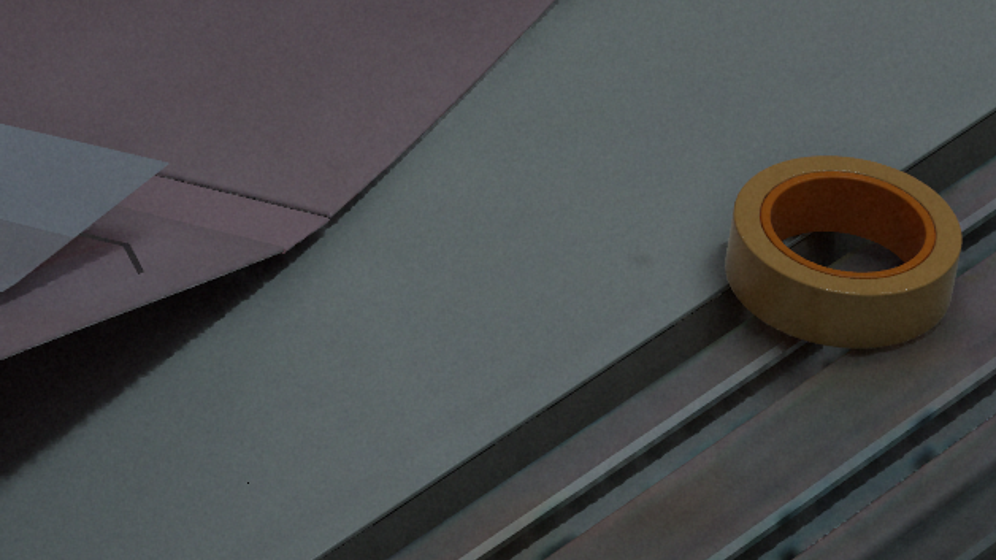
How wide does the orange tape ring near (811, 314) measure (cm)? 3.8 centimetres.
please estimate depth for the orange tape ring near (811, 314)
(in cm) 95.7 centimetres.
